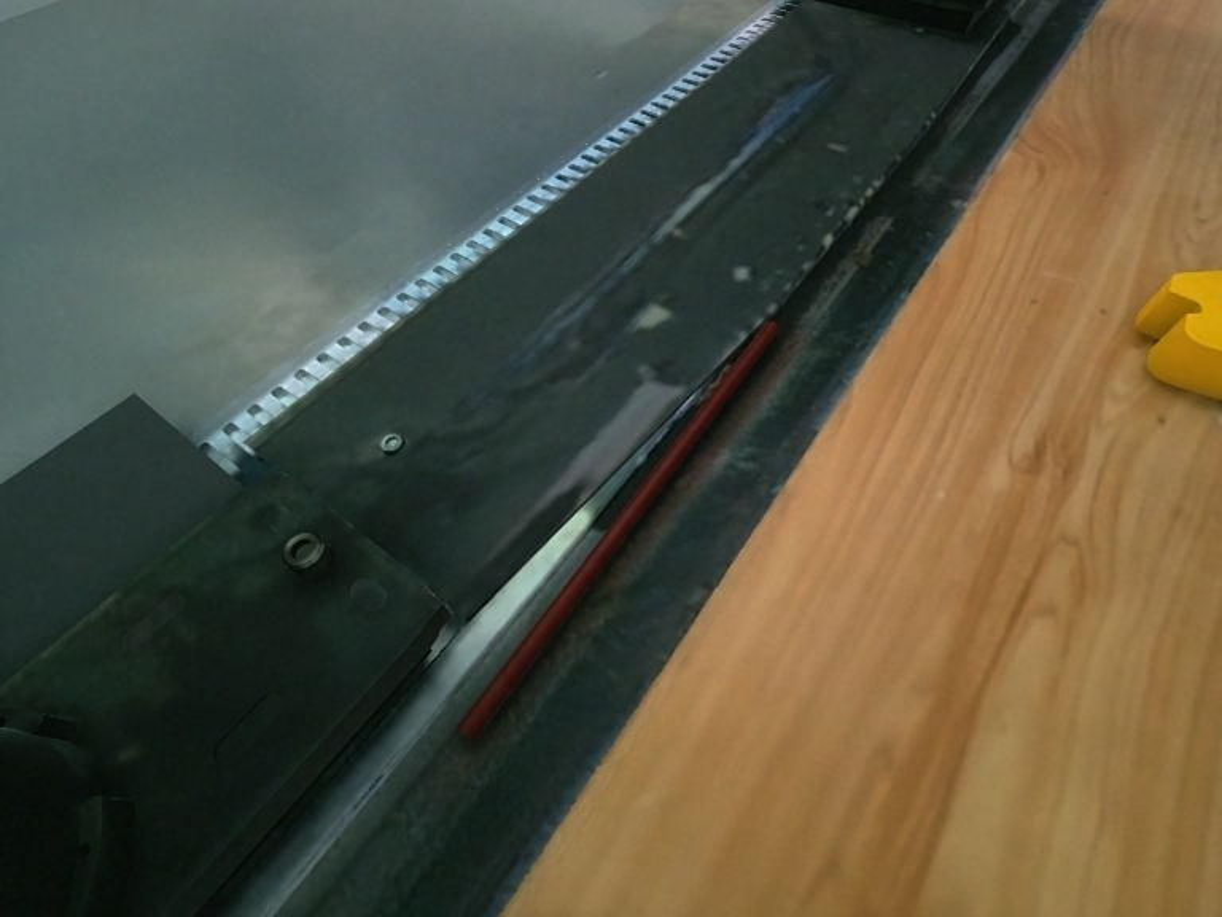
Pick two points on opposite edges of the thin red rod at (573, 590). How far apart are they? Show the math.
Actual span ~ 16.7 cm
Endpoints: (465, 735), (774, 322)
Span in the image = sqrt((774 - 465)**2 + (735 - 322)**2) = 516 px
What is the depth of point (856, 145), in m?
0.281
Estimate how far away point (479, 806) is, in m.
0.141
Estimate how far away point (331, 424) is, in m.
0.200
